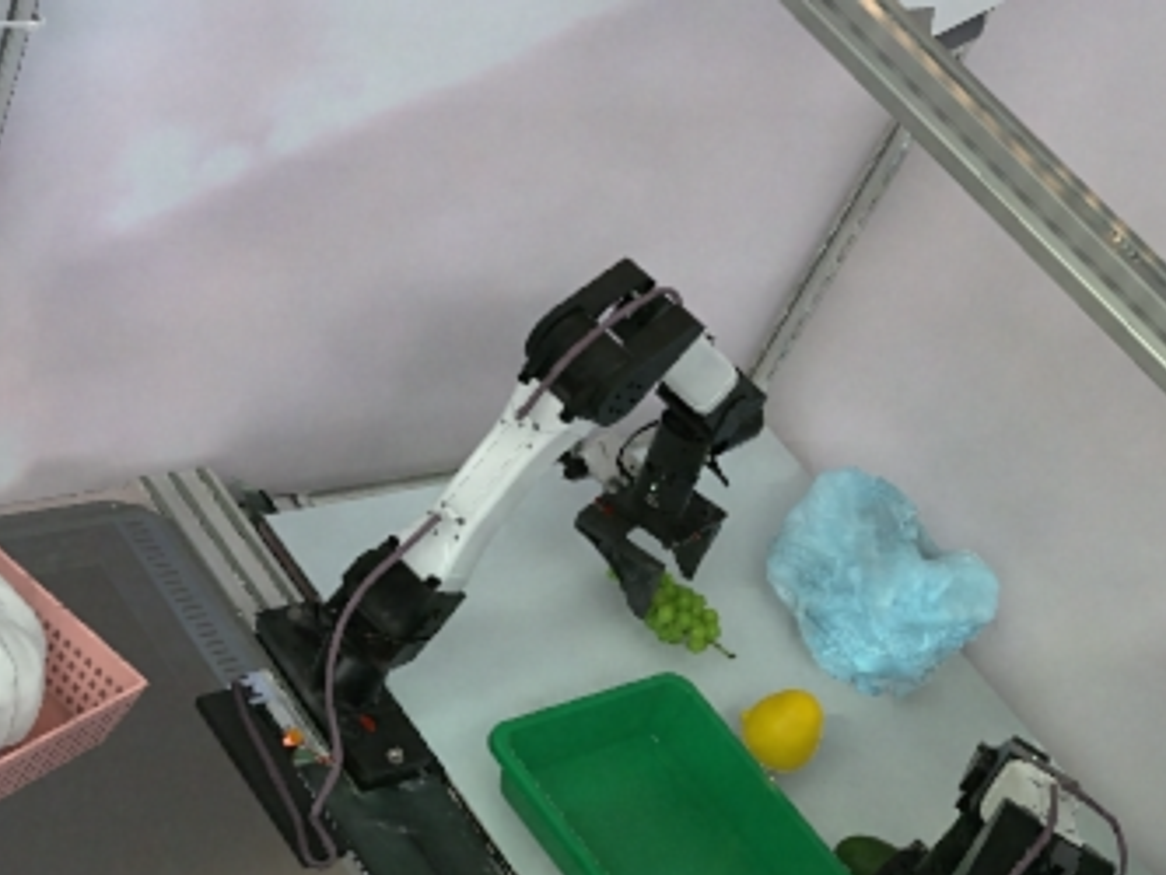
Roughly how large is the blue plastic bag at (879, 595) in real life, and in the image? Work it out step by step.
Real span ≈ 23.3 cm
Edges: (788, 517), (948, 654)
Apparent span = √((948 - 788)² + (654 - 517)²) = 211 px
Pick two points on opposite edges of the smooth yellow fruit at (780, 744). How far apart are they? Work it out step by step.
Real span ≈ 8.0 cm
Edges: (780, 693), (780, 773)
Apparent span = 773 - 693 = 80 px
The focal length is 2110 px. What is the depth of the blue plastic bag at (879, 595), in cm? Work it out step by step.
Depth = focal length · real span / apparent span = 2110 · 23.3 / 211 = 233.0 cm
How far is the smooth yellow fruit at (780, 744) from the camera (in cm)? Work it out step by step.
Depth = focal length · real span / apparent span = 2110 · 8.0 / 80 = 211.0 cm
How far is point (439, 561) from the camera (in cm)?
178.7
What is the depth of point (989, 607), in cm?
230.0
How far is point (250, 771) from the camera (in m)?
1.762
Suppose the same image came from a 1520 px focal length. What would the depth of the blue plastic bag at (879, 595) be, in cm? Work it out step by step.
Depth = focal length · real span / apparent span = 1520 · 23.3 / 211 = 167.8 cm
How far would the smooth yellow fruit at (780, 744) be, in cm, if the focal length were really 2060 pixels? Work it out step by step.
Depth = focal length · real span / apparent span = 2060 · 8.0 / 80 = 206.0 cm
